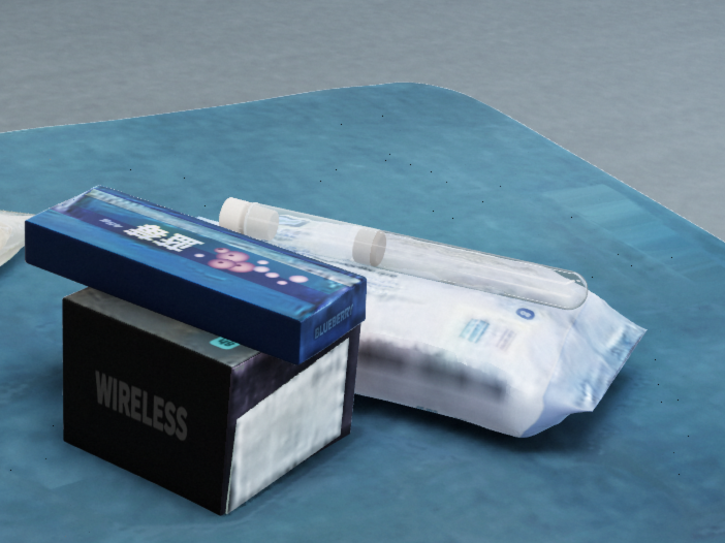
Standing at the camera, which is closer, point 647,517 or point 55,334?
point 647,517

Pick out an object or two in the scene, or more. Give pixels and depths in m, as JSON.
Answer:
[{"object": "dark blue long box", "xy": [297, 310], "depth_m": 0.792}, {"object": "clear test tube", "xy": [560, 281], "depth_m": 0.896}, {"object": "black box", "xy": [235, 407], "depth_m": 0.800}]

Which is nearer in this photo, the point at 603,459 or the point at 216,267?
the point at 216,267

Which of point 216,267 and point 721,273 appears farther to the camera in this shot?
point 721,273

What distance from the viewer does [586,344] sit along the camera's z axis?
90.9 centimetres

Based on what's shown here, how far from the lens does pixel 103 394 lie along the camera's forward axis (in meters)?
0.842

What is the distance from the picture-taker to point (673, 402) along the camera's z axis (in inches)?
37.33

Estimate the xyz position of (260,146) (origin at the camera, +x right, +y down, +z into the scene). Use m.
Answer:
(-0.070, -0.087, 1.240)

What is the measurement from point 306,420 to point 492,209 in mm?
352

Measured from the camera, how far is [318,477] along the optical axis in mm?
857

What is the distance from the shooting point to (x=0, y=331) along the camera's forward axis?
969 millimetres

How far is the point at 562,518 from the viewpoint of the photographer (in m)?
0.838

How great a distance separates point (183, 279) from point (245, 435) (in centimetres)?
7.6

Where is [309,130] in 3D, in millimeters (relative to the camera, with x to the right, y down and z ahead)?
(-38, -100, 1274)

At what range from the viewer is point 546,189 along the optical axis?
1205 mm

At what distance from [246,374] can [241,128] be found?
49.3 cm

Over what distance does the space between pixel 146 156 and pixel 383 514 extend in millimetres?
449

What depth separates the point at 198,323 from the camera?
817 millimetres
